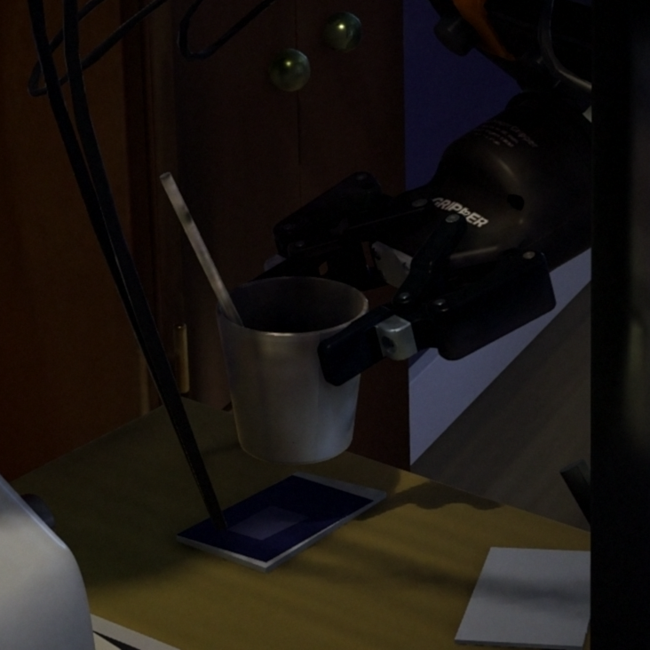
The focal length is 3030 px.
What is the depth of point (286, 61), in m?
1.850
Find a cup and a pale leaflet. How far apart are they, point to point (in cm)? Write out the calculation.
Cup: pixel (290, 423), depth ~ 133.8 cm
Pale leaflet: pixel (523, 611), depth ~ 129.3 cm
Difference in the image plane ~ 12.5 cm
Depth difference = 133.8 - 129.3 = 4.5 cm
Straight-line distance = sqrt(difference in the image plane**2 + depth difference**2) = sqrt(12.5**2 + 4.5**2) = 13.3 cm
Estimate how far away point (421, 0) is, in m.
3.237
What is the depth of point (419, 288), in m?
1.331
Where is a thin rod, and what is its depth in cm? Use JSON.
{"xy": [223, 300], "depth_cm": 134.0}
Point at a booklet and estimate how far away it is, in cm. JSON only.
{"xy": [270, 513], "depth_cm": 138.4}
